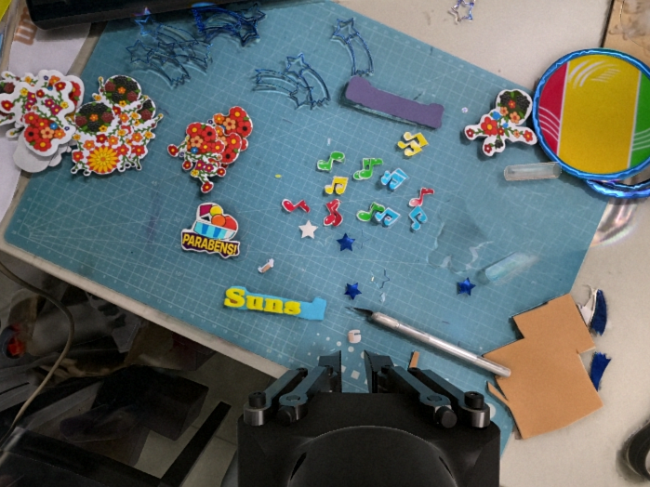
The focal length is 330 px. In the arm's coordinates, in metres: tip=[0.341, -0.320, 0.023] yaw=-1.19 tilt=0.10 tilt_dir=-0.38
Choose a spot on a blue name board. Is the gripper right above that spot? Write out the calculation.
Blue name board: pixel (306, 309)
Spot straight below the gripper: (347, 342)
Gap right in the picture ≈ -0.033 m
Gap up in the picture ≈ 0.027 m
Picture right, in the arm's axes = (cos(yaw), sin(yaw)) = (cos(-1.19), sin(-1.19)) = (0.372, -0.928)
Picture up, in the arm's axes = (-sin(yaw), cos(yaw)) = (0.928, 0.372)
Move = gap right × picture right + gap up × picture up = -0.033 × (0.372, -0.928) + 0.027 × (0.928, 0.372) = (0.013, 0.041) m
New position = tip + move = (0.341, -0.320) + (0.013, 0.041) = (0.354, -0.279) m
Distance to move = √(0.013² + 0.041²) = 0.043 m
Lined up (within 0.02 m)? 0.043 ≥ 0.02, so no
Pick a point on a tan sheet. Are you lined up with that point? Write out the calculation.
Tan sheet: pixel (537, 368)
Spot straight below the gripper: (347, 342)
Gap right in the picture ≈ 0.155 m
Gap up in the picture ≈ -0.023 m
Picture right, in the arm's axes = (cos(yaw), sin(yaw)) = (cos(-1.19), sin(-1.19)) = (0.372, -0.928)
Picture up, in the arm's axes = (-sin(yaw), cos(yaw)) = (0.928, 0.372)
Move = gap right × picture right + gap up × picture up = 0.155 × (0.372, -0.928) + (-0.023) × (0.928, 0.372) = (0.036, -0.152) m
New position = tip + move = (0.341, -0.320) + (0.036, -0.152) = (0.377, -0.472) m
Distance to move = √(0.036² + (-0.152)²) = 0.156 m
Lined up (within 0.02 m)? 0.156 ≥ 0.02, so no
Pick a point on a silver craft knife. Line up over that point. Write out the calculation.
Silver craft knife: pixel (457, 349)
Spot straight below the gripper: (347, 342)
Gap right in the picture ≈ 0.087 m
Gap up in the picture ≈ -0.006 m
Picture right, in the arm's axes = (cos(yaw), sin(yaw)) = (cos(-1.19), sin(-1.19)) = (0.372, -0.928)
Picture up, in the arm's axes = (-sin(yaw), cos(yaw)) = (0.928, 0.372)
Move = gap right × picture right + gap up × picture up = 0.087 × (0.372, -0.928) + (-0.006) × (0.928, 0.372) = (0.027, -0.083) m
New position = tip + move = (0.341, -0.320) + (0.027, -0.083) = (0.368, -0.403) m
Distance to move = √(0.027² + (-0.083)²) = 0.087 m
Lined up before the move (within 0.02 m)? 0.087 ≥ 0.02, so no
